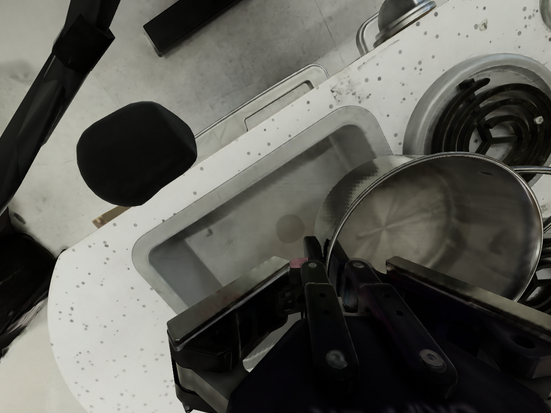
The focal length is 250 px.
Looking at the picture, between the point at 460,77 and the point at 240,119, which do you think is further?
the point at 240,119

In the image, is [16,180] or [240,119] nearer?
[16,180]

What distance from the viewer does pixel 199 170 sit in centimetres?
21.4

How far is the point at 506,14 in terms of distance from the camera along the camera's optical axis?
0.650 ft

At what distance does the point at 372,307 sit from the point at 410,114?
0.606 feet

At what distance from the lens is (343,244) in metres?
0.206

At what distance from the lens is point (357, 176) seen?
162 millimetres

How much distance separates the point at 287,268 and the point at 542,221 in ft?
0.486

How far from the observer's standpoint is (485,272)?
17.9cm

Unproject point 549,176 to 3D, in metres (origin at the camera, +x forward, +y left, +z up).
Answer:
(0.240, -0.256, 0.028)

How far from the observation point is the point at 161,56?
0.677m

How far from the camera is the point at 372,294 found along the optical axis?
95mm

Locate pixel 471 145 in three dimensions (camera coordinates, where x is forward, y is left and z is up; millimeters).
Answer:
(220, -169, 52)

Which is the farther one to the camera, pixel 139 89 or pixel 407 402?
pixel 139 89

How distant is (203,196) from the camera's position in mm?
219

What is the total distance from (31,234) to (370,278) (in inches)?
41.79

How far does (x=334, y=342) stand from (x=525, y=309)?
0.069 meters
